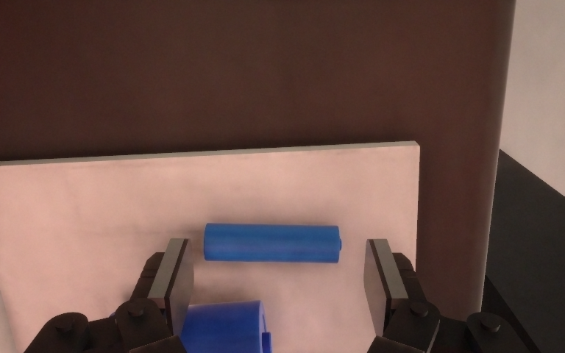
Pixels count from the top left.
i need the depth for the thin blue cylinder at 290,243 18.7 cm
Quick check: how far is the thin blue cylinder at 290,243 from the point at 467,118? 8.6 cm
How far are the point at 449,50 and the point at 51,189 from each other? 15.8 cm
